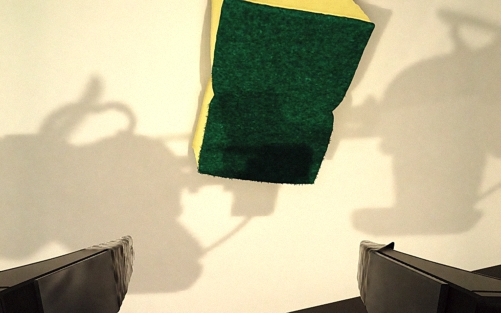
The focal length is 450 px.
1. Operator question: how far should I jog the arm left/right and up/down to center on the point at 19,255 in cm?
16.6 cm to the left, then 8.1 cm down
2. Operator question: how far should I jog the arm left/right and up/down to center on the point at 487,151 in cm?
15.9 cm to the right, then 0.1 cm up
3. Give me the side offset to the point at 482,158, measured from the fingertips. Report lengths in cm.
15.7 cm to the right
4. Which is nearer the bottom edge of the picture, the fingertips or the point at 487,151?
the fingertips
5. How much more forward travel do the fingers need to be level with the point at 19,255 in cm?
13.1 cm
